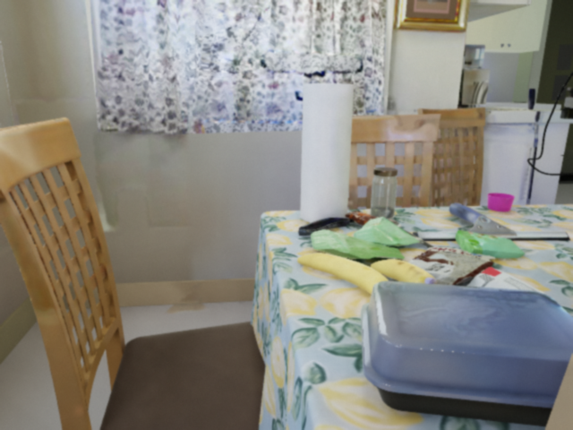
<question>how far away is the paper towel roll located at (317, 156) from the camera in this shot
In mm, please. Reply in plain English.</question>
<answer>It's 861 mm away.</answer>
<question>how far away is the light green crumpled sheet located at (390, 234) from the camera in this shot
In mm, please. Reply in plain English.</question>
<answer>It's 771 mm away.</answer>
<question>how far away is the chair located at (195, 374) from the camera in this shot
In mm, please. Reply in plain English.</question>
<answer>It's 883 mm away.</answer>
